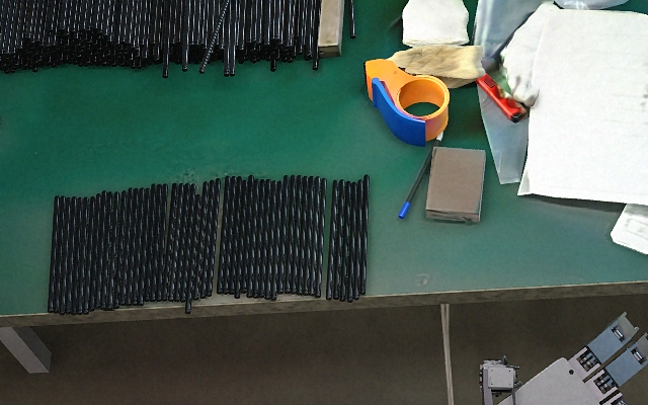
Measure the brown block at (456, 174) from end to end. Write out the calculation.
Real size: about 9.9 cm
Endpoints: (452, 219), (459, 147)
Apparent size = sqrt((459 - 452)^2 + (219 - 147)^2) = 72 px
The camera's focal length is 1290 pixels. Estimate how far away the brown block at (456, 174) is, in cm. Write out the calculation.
Depth = focal length * real size / apparent size = 1290 * 9.9 / 72 = 177.4 cm
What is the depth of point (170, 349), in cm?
242.0
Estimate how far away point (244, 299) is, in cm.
167.2
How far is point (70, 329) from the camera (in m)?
2.46
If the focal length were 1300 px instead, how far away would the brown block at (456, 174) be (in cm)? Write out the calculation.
Depth = focal length * real size / apparent size = 1300 * 9.9 / 72 = 178.8 cm
